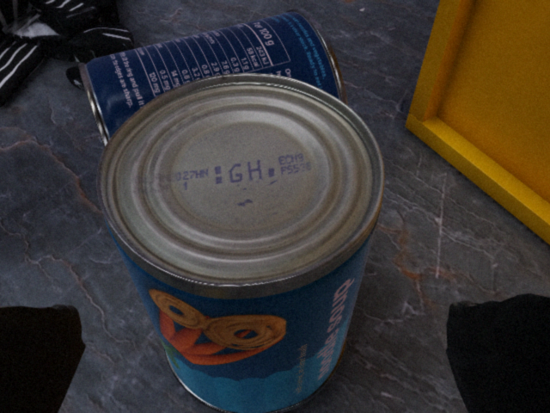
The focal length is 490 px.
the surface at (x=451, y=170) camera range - 11.6 inches
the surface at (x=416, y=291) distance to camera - 9.7 inches
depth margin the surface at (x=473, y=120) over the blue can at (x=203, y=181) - 5.2 inches
